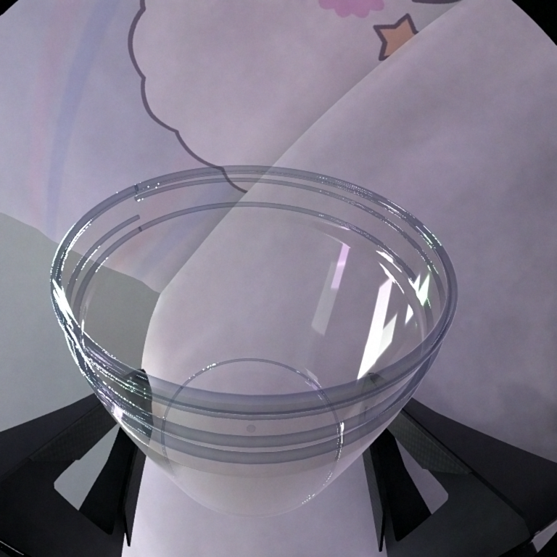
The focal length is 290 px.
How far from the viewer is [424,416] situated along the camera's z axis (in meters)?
0.061

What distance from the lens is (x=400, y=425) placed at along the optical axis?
6.4 centimetres

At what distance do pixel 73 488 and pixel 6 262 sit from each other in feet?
4.194

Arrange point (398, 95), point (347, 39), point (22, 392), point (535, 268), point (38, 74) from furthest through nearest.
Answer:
1. point (22, 392)
2. point (38, 74)
3. point (347, 39)
4. point (398, 95)
5. point (535, 268)

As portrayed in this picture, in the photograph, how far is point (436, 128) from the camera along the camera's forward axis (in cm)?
16.8

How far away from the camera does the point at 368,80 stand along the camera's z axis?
27.0cm

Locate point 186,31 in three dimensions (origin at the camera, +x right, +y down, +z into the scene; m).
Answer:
(-0.113, -0.305, 0.250)

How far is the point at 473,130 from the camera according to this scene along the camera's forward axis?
0.445ft

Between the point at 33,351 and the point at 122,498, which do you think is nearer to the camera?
the point at 122,498

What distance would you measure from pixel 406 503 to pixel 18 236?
1955 mm

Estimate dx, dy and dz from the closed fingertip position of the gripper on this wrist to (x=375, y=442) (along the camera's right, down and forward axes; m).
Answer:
(0.041, 0.015, -0.014)

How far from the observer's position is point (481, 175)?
0.119 m

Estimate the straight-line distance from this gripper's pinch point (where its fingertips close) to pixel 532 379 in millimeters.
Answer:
105

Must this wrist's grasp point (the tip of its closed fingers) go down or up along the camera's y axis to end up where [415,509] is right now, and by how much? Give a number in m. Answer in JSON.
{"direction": "down", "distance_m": 0.033}

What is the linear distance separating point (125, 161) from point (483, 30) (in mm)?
548

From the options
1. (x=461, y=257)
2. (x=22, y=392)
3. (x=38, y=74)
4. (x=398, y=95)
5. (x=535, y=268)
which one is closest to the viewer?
(x=535, y=268)

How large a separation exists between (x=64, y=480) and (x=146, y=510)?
1272 mm

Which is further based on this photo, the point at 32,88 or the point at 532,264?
the point at 32,88

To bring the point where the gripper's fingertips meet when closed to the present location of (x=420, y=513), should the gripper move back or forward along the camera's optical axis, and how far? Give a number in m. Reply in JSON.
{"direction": "back", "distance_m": 0.034}

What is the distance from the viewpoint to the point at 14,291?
110.6 cm

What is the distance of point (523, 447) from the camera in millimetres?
63

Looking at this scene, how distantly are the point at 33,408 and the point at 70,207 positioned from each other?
118.6 cm

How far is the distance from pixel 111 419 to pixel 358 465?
0.117 m

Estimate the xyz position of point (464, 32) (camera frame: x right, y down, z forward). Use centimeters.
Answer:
(16.1, -21.4, 14.6)

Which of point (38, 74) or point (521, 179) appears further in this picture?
point (38, 74)

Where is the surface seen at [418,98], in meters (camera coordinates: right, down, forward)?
(0.115, -0.149, 0.185)

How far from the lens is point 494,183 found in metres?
0.110
